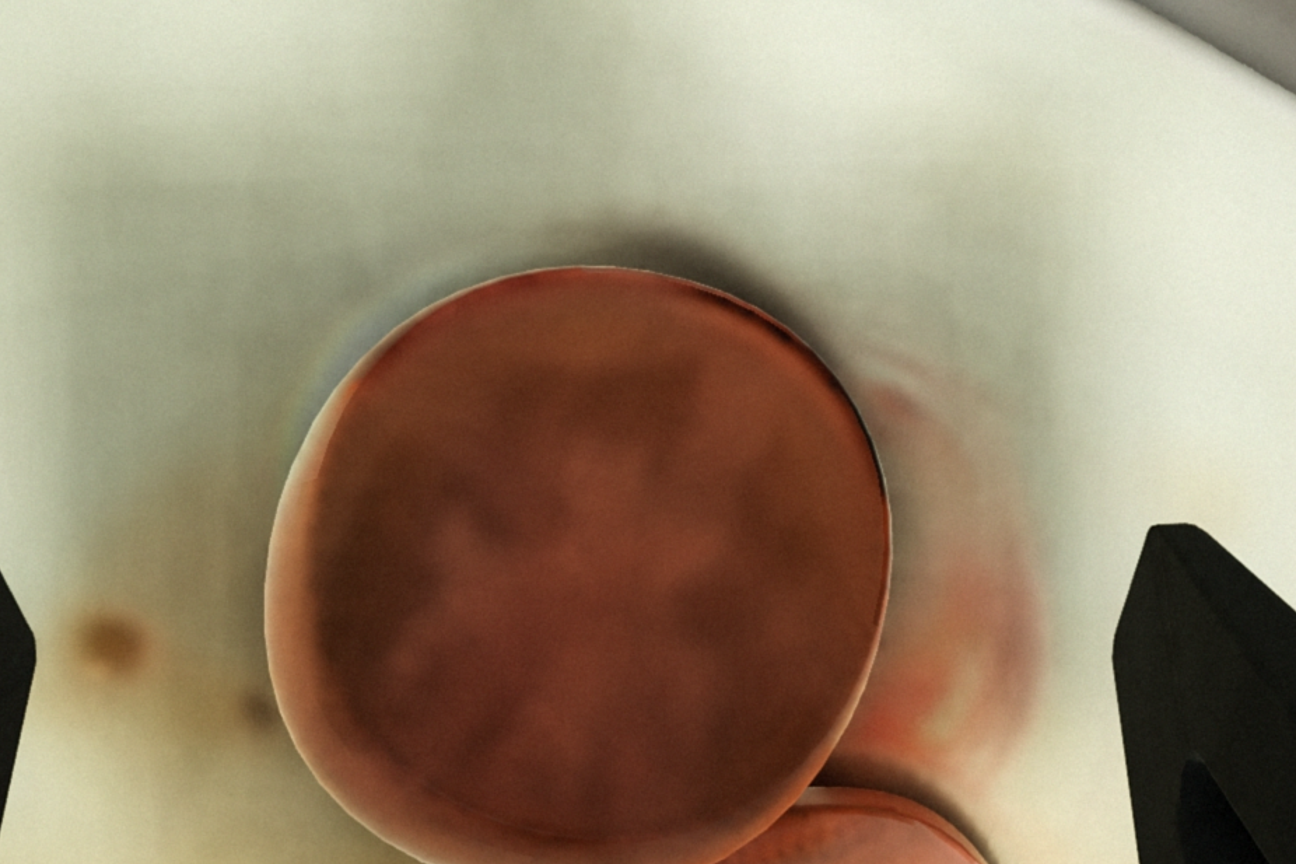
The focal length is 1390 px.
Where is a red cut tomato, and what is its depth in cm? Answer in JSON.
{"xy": [661, 636], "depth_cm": 13.3}
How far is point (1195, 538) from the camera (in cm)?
8.8
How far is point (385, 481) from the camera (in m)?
0.131
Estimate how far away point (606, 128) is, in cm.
16.7
